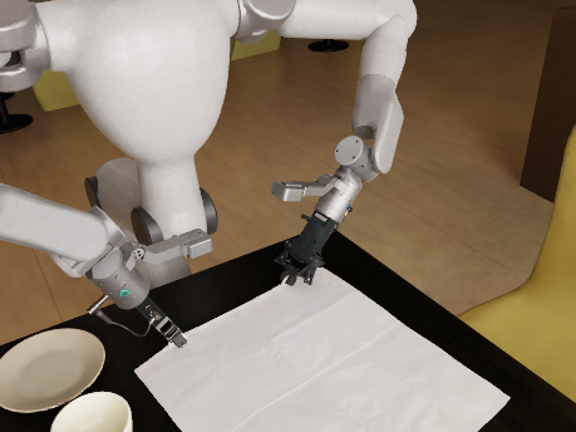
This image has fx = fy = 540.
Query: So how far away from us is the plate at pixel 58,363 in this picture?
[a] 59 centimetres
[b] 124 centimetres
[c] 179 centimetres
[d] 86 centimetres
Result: [d] 86 centimetres
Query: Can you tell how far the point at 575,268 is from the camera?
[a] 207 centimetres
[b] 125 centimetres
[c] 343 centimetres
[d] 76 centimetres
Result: [b] 125 centimetres
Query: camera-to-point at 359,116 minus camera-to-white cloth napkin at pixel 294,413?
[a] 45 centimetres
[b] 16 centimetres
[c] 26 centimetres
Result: [c] 26 centimetres
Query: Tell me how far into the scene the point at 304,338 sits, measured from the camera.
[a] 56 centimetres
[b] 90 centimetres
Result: [b] 90 centimetres
